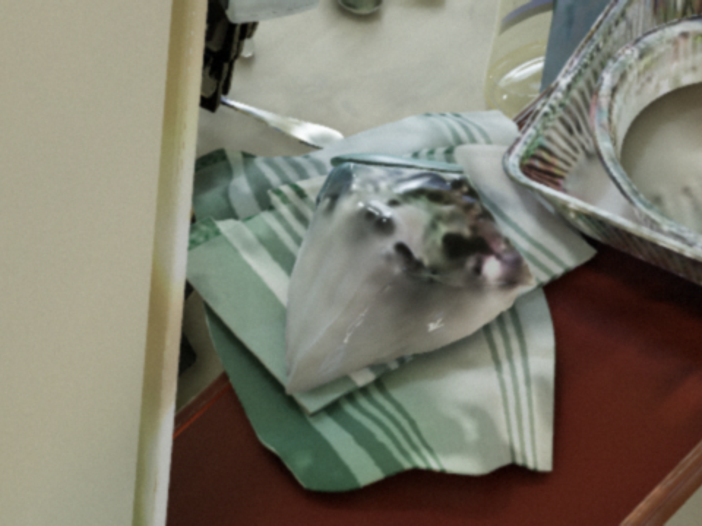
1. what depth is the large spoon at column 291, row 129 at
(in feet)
The large spoon at column 291, row 129 appears at a camera distance of 7.3 feet.
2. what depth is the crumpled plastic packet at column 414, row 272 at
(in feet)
The crumpled plastic packet at column 414, row 272 appears at a camera distance of 6.2 feet.
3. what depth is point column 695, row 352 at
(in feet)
Point column 695, row 352 appears at a camera distance of 6.4 feet.
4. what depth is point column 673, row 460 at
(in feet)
Point column 673, row 460 appears at a camera distance of 6.2 feet.
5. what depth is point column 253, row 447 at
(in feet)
Point column 253, row 447 appears at a camera distance of 6.1 feet.
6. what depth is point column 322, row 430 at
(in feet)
Point column 322, row 430 appears at a camera distance of 6.2 feet.
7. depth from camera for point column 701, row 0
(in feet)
The range from the camera to point column 701, row 0 is 6.9 feet.
